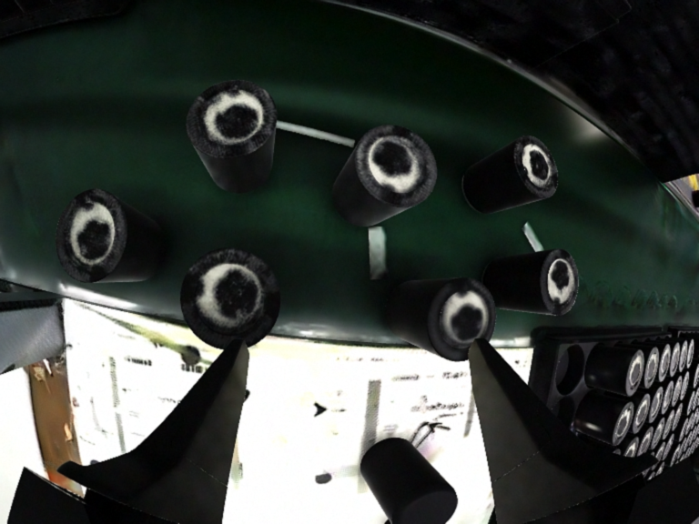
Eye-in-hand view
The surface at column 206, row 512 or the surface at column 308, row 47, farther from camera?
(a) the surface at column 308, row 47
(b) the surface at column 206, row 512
(a) the surface at column 308, row 47
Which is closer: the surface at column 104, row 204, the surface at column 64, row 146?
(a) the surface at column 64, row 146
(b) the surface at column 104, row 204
(b) the surface at column 104, row 204
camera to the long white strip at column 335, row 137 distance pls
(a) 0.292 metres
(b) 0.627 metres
(a) 0.292 metres
